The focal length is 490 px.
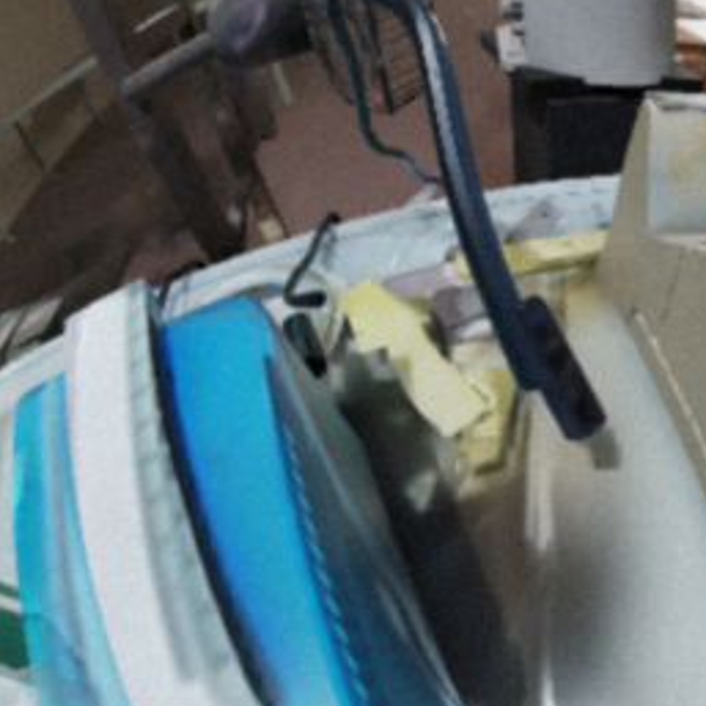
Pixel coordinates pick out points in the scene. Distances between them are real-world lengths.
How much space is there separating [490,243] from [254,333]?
0.210ft

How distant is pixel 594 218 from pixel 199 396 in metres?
0.23

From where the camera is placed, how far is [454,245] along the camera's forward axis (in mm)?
260

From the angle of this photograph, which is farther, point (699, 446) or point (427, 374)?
point (427, 374)

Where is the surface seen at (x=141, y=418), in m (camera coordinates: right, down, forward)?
(-0.054, 0.014, 0.116)

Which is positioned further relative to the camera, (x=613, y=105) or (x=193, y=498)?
(x=613, y=105)

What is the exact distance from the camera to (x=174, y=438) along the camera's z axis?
0.11 m

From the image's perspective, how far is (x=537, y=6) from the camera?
33.5 centimetres

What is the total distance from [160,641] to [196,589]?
1.4cm

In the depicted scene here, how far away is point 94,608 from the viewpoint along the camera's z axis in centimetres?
9.5

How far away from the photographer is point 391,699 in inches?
3.32

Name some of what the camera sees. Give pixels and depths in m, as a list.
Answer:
- blue box (284, 438): 0.110 m

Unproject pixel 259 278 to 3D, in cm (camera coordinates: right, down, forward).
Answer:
(-5.2, -4.1, 26.6)

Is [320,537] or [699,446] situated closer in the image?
[320,537]

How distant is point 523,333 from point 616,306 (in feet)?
0.40

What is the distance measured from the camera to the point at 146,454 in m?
0.11

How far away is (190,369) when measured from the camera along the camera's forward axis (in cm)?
12.9

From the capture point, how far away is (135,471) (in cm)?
10.7
